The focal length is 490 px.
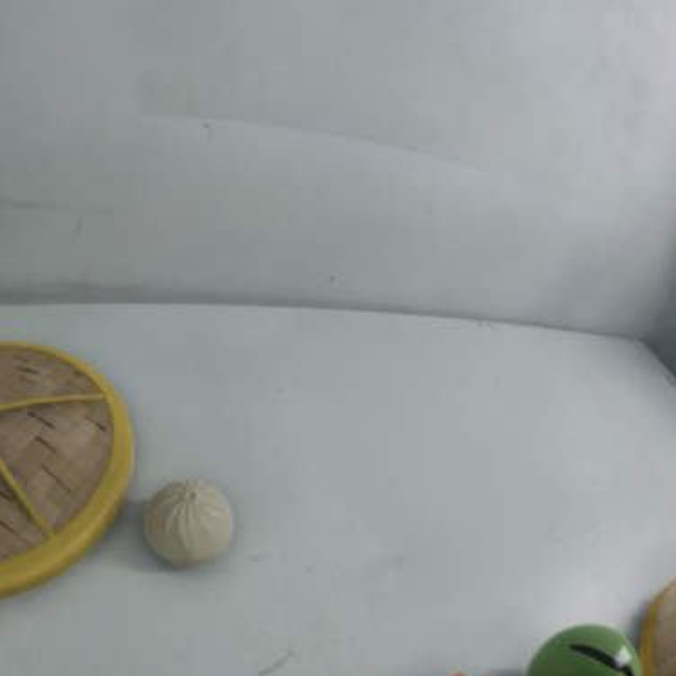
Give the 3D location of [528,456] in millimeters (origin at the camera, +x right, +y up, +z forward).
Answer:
(184, -106, 429)

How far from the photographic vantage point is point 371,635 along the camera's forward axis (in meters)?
0.247

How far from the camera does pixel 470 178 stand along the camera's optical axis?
0.503 meters

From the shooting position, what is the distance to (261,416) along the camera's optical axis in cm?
37.1

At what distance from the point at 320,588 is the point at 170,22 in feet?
1.399

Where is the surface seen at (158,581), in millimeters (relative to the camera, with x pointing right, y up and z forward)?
(-100, -137, 236)

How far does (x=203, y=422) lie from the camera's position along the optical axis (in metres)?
0.348

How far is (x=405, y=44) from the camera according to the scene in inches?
15.43

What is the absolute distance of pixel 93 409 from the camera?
0.299 meters

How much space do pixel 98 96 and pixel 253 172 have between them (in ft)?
0.508

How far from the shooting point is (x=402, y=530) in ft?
1.047

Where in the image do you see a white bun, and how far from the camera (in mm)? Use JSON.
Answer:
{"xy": [205, 526], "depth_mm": 240}

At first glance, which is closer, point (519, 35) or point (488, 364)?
point (519, 35)

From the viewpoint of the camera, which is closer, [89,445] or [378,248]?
[89,445]

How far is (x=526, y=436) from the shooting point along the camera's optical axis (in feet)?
1.487

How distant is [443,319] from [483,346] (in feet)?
0.199

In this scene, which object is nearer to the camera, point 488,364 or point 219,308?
point 219,308

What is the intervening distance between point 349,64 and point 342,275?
0.225 meters
